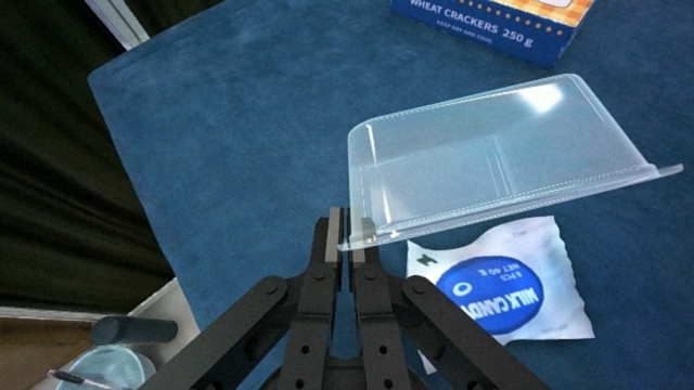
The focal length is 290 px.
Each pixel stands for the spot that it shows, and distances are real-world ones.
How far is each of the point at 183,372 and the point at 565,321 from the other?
0.228 metres

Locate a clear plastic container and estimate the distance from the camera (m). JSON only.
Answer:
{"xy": [517, 160], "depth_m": 0.117}

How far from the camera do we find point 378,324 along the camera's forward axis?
92mm

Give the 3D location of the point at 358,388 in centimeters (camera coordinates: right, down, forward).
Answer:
(0.3, 5.6, 8.3)

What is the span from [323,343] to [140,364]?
948 millimetres

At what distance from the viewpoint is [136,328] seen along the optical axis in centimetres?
73.0

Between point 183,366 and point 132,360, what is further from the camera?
point 132,360

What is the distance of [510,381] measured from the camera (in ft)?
0.273

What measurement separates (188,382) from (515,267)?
0.204 metres

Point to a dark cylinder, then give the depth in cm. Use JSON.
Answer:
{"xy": [113, 330], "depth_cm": 67.6}

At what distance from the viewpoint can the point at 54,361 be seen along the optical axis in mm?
824

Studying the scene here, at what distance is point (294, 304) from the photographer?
10.8 cm

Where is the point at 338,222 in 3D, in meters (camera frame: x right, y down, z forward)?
(-0.004, 0.013, 0.136)

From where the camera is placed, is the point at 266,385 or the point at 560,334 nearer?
the point at 266,385

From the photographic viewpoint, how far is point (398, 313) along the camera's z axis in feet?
0.365

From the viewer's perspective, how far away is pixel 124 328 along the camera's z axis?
697mm

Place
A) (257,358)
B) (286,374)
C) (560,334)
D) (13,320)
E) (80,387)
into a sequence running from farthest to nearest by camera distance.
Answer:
(80,387) → (13,320) → (560,334) → (257,358) → (286,374)

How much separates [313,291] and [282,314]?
0.016 meters

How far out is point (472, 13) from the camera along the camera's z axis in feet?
1.019
